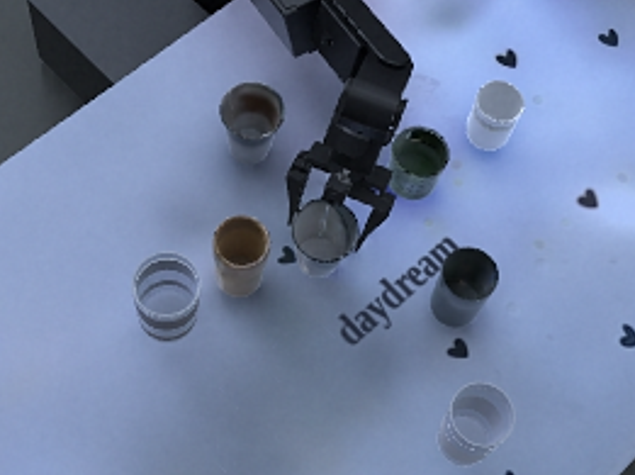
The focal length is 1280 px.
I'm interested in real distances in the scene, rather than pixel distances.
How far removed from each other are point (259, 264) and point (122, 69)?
0.90 metres

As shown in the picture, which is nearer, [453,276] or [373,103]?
[373,103]

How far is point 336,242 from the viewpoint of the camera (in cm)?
163.1

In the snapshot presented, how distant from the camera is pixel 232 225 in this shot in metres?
1.56

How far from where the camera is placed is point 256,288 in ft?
5.34

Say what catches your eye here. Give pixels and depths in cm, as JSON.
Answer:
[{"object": "green cup", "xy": [424, 152], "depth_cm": 171.6}, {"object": "white cup", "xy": [497, 103], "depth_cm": 172.7}, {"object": "silver metal tumbler", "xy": [334, 237], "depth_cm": 162.9}, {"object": "clear plastic cup", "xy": [487, 420], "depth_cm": 156.6}, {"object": "tan cylindrical cup", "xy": [234, 235], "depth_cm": 158.9}, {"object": "dark gray cup", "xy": [463, 293], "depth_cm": 165.5}]

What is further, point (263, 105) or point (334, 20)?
point (263, 105)

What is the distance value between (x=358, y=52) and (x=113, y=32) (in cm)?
94.4

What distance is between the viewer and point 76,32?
234.0cm

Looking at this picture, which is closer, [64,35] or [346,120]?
[346,120]

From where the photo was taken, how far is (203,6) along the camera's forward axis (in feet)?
7.79

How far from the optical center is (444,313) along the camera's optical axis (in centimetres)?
160.8

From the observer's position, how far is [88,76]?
7.826 feet

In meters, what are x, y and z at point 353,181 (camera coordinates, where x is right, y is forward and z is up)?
(0.042, 1.466, 0.064)

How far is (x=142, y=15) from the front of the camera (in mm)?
2367

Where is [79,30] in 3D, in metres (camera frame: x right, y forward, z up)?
(-0.442, 2.343, 0.381)

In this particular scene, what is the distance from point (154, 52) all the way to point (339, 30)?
0.86 m

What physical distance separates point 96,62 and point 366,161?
975 millimetres
